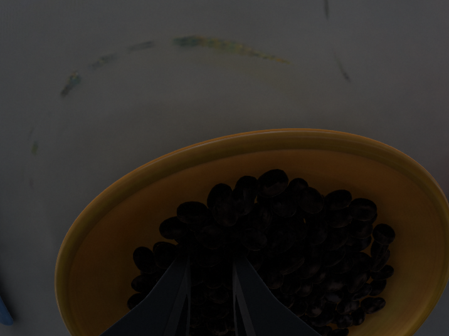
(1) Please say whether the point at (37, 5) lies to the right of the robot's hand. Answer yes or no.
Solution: no
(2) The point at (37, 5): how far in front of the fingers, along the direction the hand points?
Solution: 38 mm
